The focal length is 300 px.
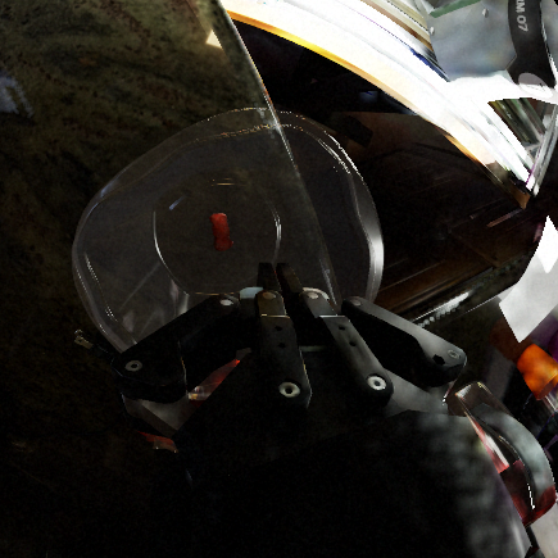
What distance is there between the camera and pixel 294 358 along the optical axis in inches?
3.36

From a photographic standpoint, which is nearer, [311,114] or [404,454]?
[404,454]

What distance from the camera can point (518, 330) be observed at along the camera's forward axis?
0.393 meters

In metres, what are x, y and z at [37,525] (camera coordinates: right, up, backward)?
(-0.449, -0.482, -0.311)

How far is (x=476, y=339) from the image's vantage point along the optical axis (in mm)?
374

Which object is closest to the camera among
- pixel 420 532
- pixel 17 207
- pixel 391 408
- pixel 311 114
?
pixel 420 532

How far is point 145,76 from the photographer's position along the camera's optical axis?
164 millimetres

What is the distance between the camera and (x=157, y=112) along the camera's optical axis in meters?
0.179

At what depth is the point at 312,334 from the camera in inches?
4.51

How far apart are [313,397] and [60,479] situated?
0.617 meters

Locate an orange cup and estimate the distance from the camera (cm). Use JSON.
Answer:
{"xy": [532, 361], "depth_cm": 41.0}

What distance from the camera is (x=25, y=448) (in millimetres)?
322

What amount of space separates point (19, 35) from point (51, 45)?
3.5 centimetres

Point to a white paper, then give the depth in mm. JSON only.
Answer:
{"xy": [538, 294], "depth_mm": 364}

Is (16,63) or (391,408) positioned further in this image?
(16,63)

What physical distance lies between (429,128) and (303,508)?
1.454 m

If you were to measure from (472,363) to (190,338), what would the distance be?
18.45 inches

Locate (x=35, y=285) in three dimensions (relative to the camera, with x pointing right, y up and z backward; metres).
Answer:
(-0.218, -0.002, -0.213)

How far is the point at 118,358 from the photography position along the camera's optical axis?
0.079m
